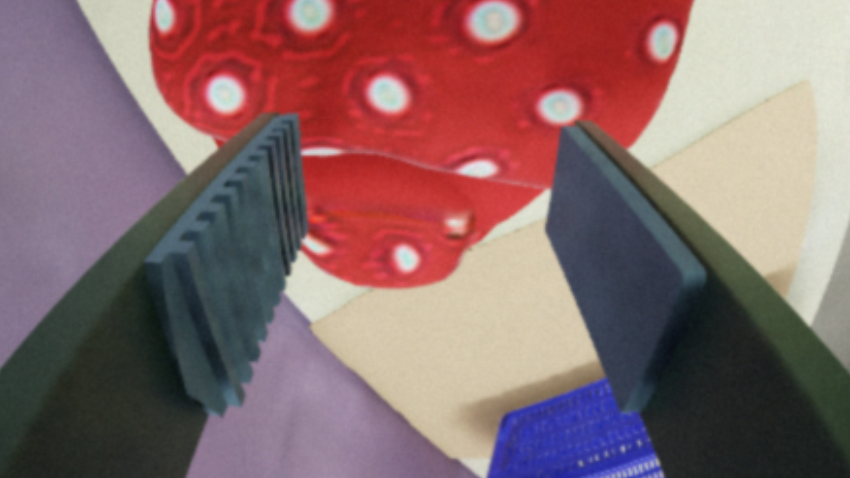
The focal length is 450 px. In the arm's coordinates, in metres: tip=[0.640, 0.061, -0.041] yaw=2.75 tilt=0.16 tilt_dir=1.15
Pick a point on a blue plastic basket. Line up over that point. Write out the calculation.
Blue plastic basket: at (521, 467)
Going straight down, the gripper lands at: (426, 101)
Error right in the picture: about 0.092 m
Error up in the picture: about -0.351 m
Picture right, in the arm's axes = (cos(yaw), sin(yaw)) = (cos(2.75), sin(2.75)) = (-0.924, 0.382)
Picture up, in the arm's axes = (-sin(yaw), cos(yaw)) = (-0.382, -0.924)
Move = error right * picture right + error up * picture up = 0.092 * (-0.924, 0.382) + (-0.351) * (-0.382, -0.924) = (0.049, 0.359) m
New position = tip + move = (0.640, 0.061) + (0.049, 0.359) = (0.689, 0.420) m
Length of the move = sqrt(0.049^2 + 0.359^2) = 0.362 m
Lined up before the move (within 0.02 m)? 0.362 >= 0.02, so no
